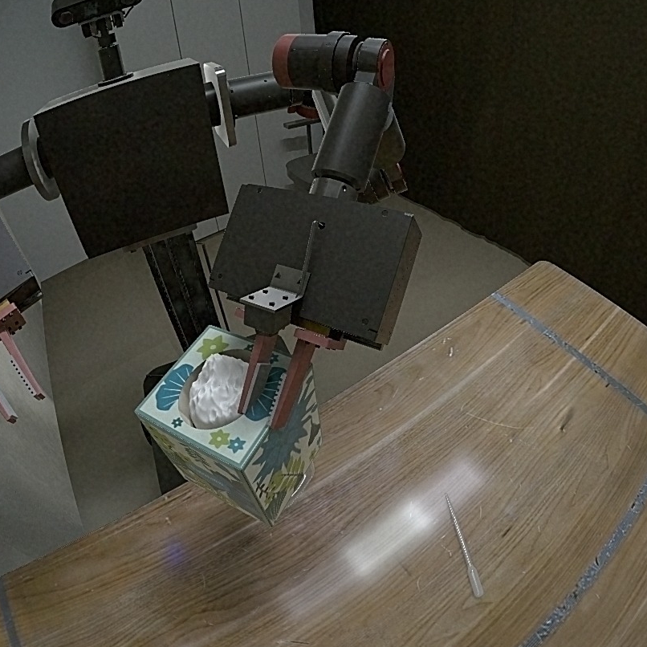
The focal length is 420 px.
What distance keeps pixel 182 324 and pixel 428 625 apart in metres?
1.074

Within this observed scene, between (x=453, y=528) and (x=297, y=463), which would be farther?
(x=453, y=528)

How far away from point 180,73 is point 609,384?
0.911 metres

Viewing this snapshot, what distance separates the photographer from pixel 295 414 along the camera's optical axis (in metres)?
0.335

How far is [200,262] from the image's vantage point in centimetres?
109.0

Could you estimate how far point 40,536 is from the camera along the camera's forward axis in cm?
94.4

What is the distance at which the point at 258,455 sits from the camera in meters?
0.291

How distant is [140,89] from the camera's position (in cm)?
55.8

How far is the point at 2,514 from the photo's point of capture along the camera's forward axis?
813mm

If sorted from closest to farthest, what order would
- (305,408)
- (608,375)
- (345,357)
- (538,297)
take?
(305,408), (608,375), (538,297), (345,357)

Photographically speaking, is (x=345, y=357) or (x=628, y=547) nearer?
(x=628, y=547)

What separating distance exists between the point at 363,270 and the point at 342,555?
387 mm

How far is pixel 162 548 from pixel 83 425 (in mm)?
1475

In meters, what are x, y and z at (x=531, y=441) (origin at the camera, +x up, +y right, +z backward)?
(-0.179, 0.320, -0.567)

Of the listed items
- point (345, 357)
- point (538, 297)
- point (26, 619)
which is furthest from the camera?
point (345, 357)

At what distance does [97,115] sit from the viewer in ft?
1.816

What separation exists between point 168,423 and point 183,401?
28 millimetres

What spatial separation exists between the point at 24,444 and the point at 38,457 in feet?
0.295

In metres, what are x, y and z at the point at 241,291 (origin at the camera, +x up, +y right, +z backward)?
(0.023, -0.060, -0.301)

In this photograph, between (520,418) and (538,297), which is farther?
(538,297)

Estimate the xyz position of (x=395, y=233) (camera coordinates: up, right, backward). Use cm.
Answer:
(5.8, 4.7, -26.4)

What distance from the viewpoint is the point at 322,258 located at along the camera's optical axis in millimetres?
281

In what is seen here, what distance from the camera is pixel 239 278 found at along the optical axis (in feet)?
0.994
